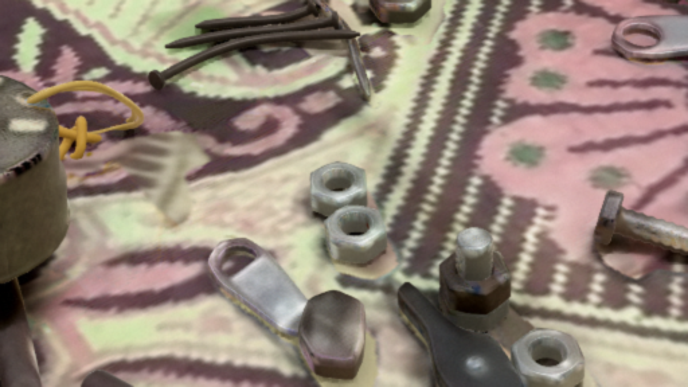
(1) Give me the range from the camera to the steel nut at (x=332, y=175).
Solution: 14.8 inches.
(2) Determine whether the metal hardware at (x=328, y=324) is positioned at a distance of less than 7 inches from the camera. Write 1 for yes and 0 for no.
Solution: 0
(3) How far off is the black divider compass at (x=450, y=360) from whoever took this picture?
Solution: 13.1 inches.
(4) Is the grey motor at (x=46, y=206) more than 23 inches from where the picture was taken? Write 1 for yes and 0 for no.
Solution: 0
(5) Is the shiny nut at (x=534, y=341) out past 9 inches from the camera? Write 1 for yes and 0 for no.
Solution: 1
